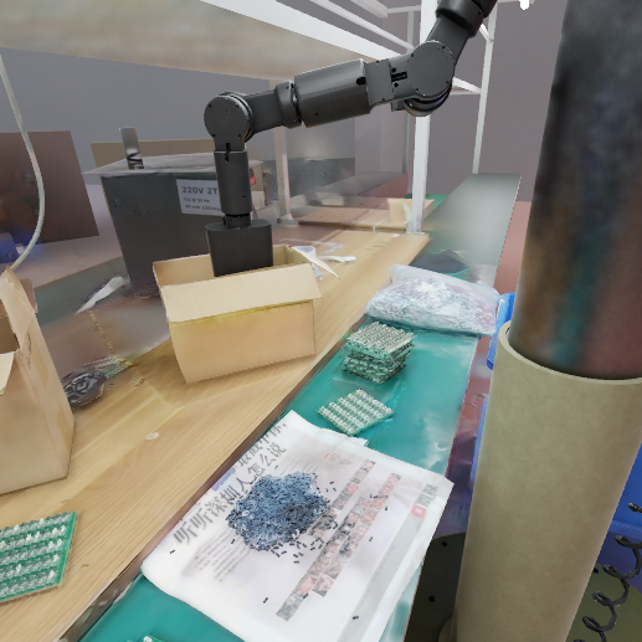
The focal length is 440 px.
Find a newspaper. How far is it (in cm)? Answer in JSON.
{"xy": [304, 641], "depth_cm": 37.6}
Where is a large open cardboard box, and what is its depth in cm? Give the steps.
Location: (232, 324)
Opposite edges: (167, 324), (318, 287)
Size in the image = sqrt((318 - 167)^2 + (324 - 287)^2) = 155 px
Physical size: about 23.1 cm
Depth = focal length * physical size / size in the image = 440 * 23.1 / 155 = 65.6 cm
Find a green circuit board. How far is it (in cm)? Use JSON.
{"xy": [26, 555], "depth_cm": 42.3}
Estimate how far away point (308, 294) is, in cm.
67.1
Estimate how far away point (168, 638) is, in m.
0.382
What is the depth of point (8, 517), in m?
0.472
